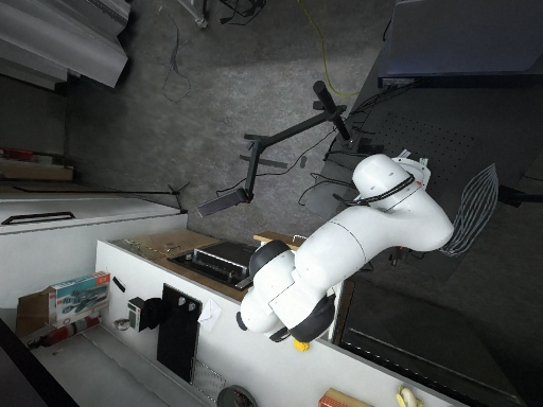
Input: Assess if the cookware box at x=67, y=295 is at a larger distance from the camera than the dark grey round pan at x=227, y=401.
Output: yes
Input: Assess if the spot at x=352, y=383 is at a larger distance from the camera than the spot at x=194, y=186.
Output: no
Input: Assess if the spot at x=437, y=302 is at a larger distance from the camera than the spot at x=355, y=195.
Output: yes
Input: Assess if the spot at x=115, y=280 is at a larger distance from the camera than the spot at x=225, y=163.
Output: no
